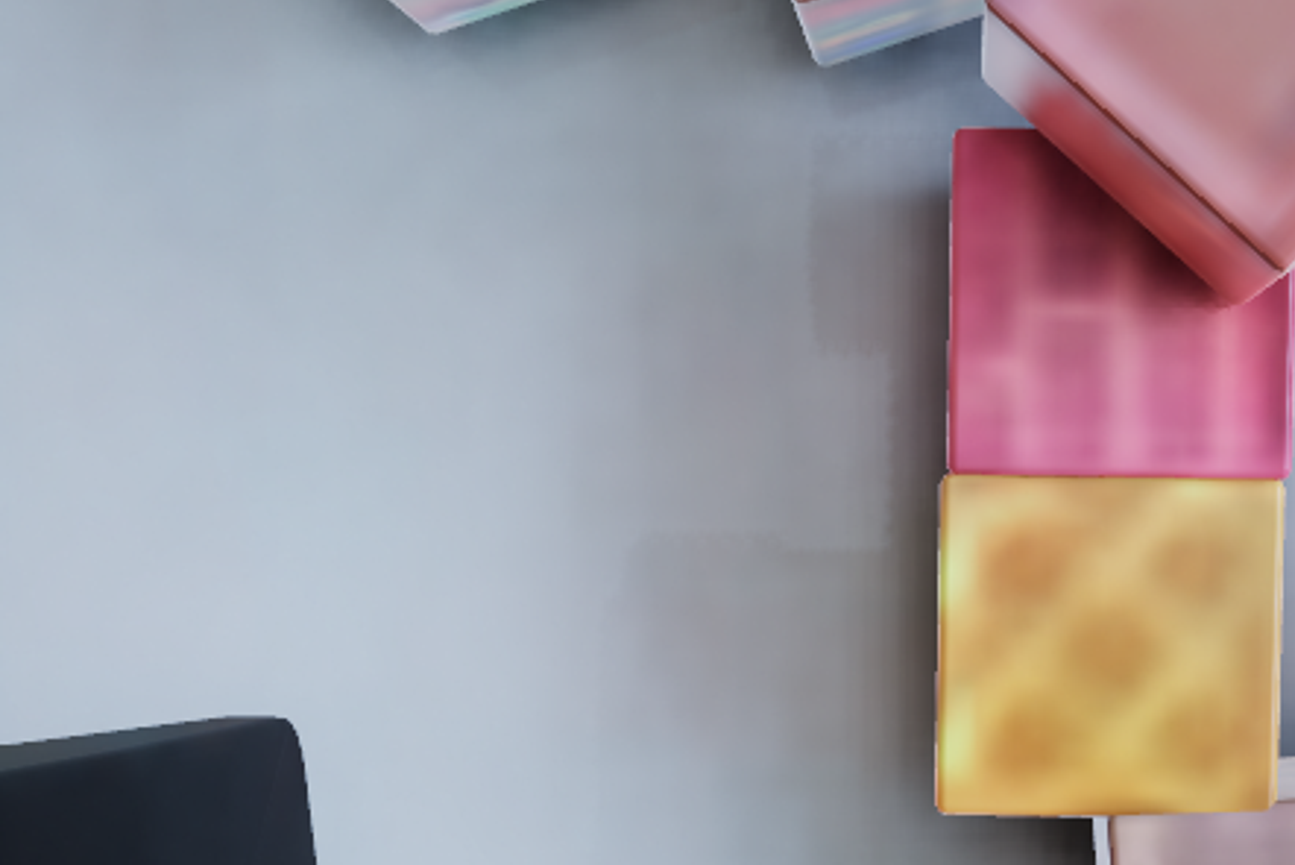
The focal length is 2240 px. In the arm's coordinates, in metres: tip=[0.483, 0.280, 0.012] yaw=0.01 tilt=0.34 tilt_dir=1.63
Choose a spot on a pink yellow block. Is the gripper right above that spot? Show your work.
Pink yellow block: pixel (1062, 441)
Where the gripper would land: (906, 692)
Offset right in the image ≈ 0.010 m
Offset up in the image ≈ 0.016 m
Image right, in the arm's axes = (cos(yaw), sin(yaw)) = (cos(0.01), sin(0.01)) = (1.000, 0.010)
Image up, in the arm's axes = (-sin(yaw), cos(yaw)) = (-0.010, 1.000)
Move = offset right × image right + offset up × image up = 0.010 × (1.000, 0.010) + 0.016 × (-0.010, 1.000) = (0.010, 0.016) m
Goal = tip + move = (0.483, 0.280) + (0.010, 0.016) = (0.493, 0.296) m
Distance to move = √(0.010² + 0.016²) = 0.019 m
Lined up (within 0.02 m)? 0.019 < 0.02, so yes
